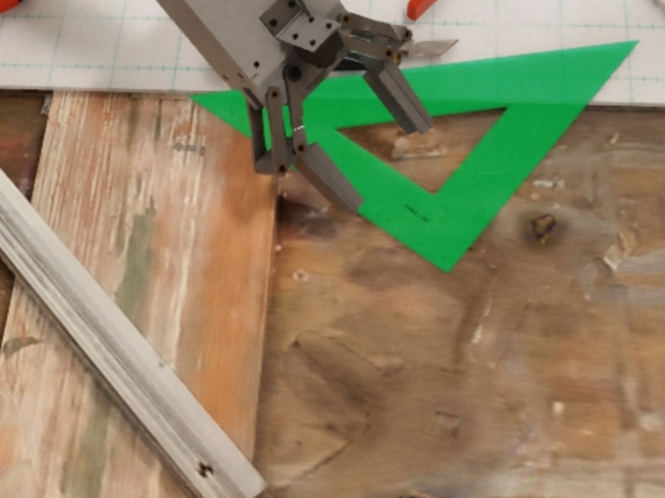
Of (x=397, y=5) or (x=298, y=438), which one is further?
(x=397, y=5)

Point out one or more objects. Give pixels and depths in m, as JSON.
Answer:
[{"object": "paint stained wooden plank", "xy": [183, 257], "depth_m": 0.877}]

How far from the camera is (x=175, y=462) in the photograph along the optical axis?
795 millimetres

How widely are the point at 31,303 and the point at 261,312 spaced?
0.165 metres

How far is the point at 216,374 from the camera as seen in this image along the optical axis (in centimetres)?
83.1

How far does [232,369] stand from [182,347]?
3.9 centimetres

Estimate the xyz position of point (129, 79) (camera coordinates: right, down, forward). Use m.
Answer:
(-0.158, -0.132, 0.950)

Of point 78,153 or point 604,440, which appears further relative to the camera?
point 78,153

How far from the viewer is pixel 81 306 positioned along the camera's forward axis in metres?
0.857

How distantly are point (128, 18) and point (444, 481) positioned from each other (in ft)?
1.476

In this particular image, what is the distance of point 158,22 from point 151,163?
131 millimetres

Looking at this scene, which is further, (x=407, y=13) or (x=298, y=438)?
(x=407, y=13)

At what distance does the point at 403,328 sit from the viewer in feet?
2.793

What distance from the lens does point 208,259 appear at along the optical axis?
87.5 cm

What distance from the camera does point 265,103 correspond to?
0.793m

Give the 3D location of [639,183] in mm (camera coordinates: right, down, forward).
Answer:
(222, -47, 897)

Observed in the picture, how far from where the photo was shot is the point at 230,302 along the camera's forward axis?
0.857 metres

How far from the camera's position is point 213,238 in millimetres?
883
